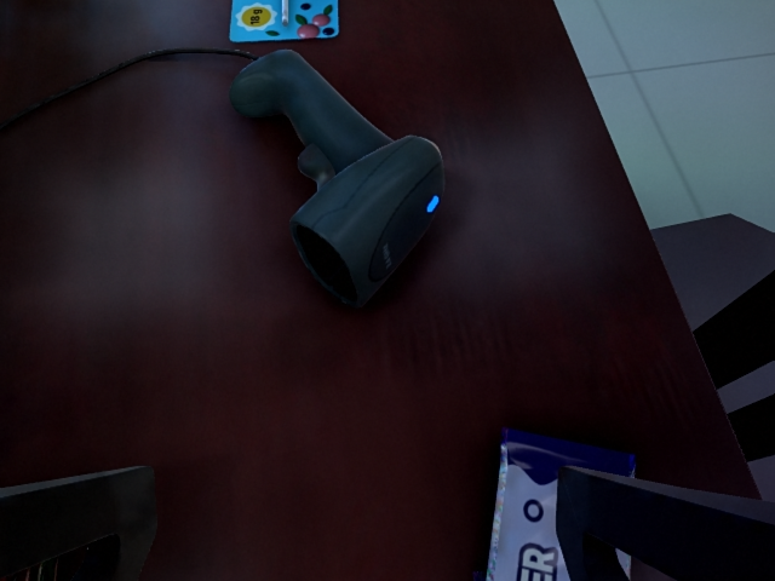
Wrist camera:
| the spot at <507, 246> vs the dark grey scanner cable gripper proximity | the spot at <507, 246> |
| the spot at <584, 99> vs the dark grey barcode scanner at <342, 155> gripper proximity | the dark grey barcode scanner at <342, 155> |
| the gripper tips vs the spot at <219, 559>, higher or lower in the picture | higher |
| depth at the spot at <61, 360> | 0.28 m |
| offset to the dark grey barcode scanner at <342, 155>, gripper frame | left by 0.02 m, up by 0.08 m, forward by 0.19 m |
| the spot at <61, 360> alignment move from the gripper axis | left by 0.16 m, down by 0.02 m |
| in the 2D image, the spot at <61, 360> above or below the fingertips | above |
